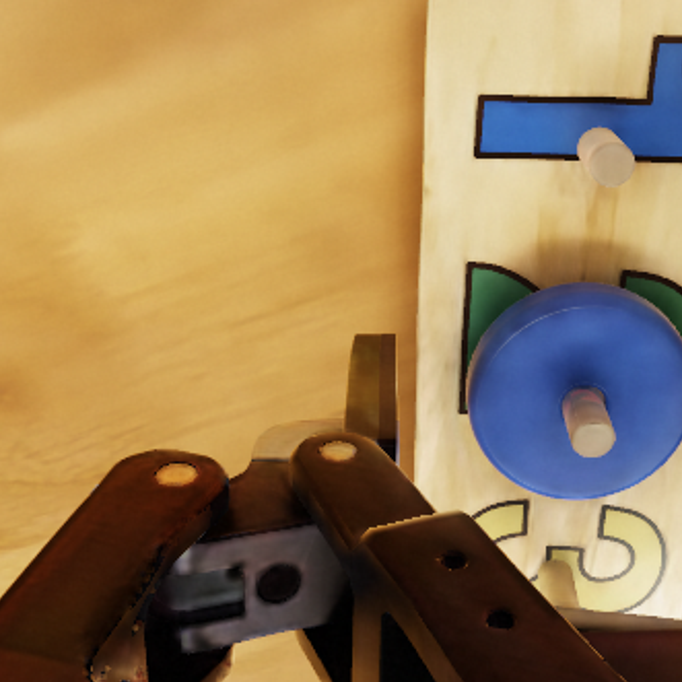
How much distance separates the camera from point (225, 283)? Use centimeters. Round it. 18 cm
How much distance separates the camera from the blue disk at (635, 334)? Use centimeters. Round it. 16 cm
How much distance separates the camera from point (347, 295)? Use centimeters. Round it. 18 cm
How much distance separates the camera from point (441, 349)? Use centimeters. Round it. 17 cm
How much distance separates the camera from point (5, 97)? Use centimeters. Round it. 17 cm
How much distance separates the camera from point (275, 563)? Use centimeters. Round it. 12 cm
